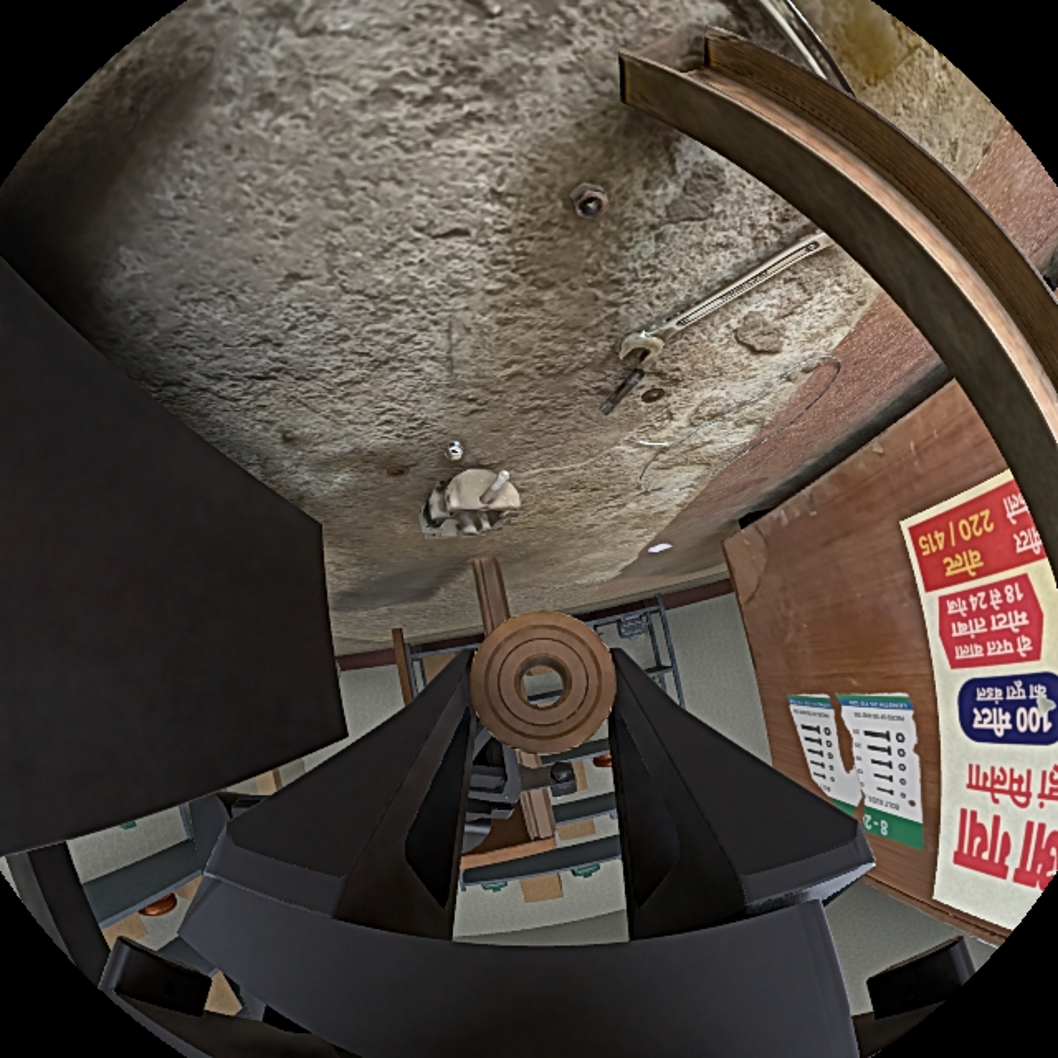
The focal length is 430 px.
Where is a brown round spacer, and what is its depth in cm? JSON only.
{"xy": [571, 655], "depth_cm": 9.4}
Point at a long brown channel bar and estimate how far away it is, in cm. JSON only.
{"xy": [751, 113], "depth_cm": 7.2}
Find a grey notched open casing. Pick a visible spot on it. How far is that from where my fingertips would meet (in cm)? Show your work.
Where the fingertips would meet: at (541, 666), depth ≈ 10.8 cm
Grey notched open casing: at (450, 495), depth ≈ 43.4 cm
Forward = object depth − fingertip depth = 43.4 − 10.8 = 32.6 cm
Right of the fingertips ≈ -8.3 cm
Down from the fingertips ≈ -7.0 cm
Total distance = √(forward² + right² + down²) = √(32.6² + (-8.3)² + (-7.0)²) = 34.4 cm
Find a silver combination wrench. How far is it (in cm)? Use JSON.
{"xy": [757, 273], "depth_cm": 22.1}
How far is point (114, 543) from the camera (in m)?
0.133
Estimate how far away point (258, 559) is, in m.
0.268
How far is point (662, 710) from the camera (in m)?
0.070
